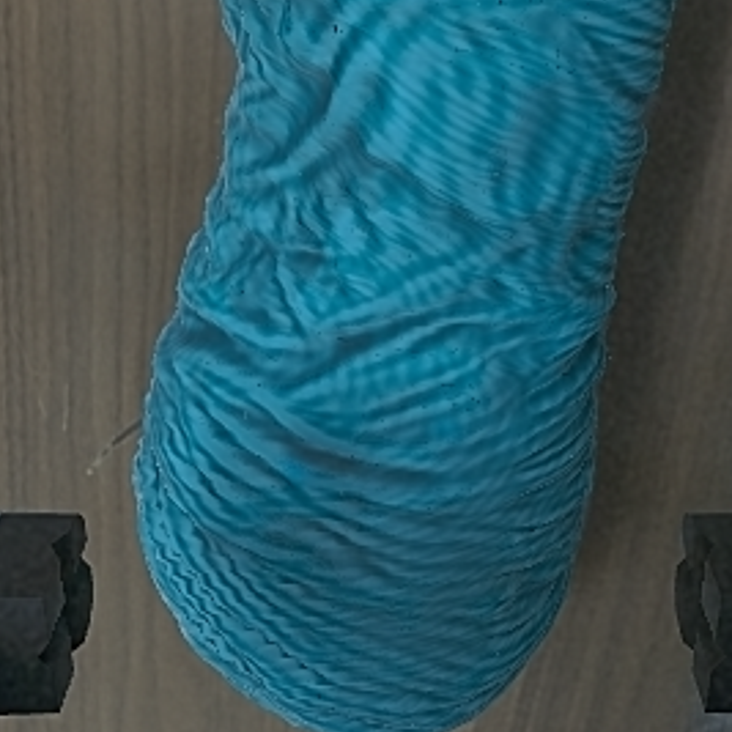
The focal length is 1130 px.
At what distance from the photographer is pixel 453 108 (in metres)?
0.180

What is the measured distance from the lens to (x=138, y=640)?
0.416 meters

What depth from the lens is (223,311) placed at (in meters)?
0.234

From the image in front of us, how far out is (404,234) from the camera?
0.664 feet

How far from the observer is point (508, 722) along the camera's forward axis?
397mm

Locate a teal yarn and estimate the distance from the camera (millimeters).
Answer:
(483, 31), 172 millimeters

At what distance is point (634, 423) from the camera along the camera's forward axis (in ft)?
1.076
